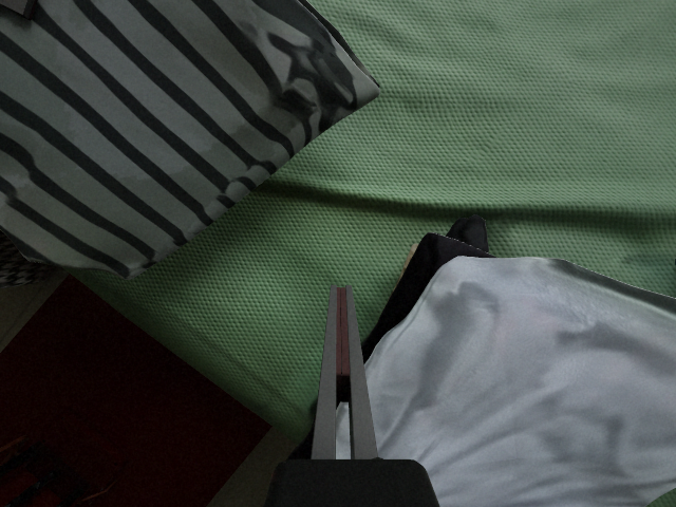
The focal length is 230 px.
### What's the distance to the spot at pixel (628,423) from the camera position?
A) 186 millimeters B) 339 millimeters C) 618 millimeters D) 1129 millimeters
A) 186 millimeters

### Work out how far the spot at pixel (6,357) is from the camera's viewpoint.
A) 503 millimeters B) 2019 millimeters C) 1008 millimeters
A) 503 millimeters

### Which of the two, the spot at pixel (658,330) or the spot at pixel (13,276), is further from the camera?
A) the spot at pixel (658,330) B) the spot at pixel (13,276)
B) the spot at pixel (13,276)

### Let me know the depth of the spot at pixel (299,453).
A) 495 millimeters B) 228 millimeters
B) 228 millimeters

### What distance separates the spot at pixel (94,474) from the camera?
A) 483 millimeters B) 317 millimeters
A) 483 millimeters

